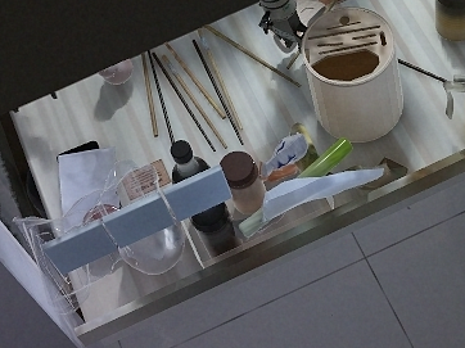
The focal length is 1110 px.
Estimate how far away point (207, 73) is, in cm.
204.7
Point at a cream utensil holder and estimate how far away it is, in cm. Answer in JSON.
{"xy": [366, 54], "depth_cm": 184.0}
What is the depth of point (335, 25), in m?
1.820
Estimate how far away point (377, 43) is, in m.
1.794
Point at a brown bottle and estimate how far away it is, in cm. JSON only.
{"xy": [457, 14], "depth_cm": 192.4}
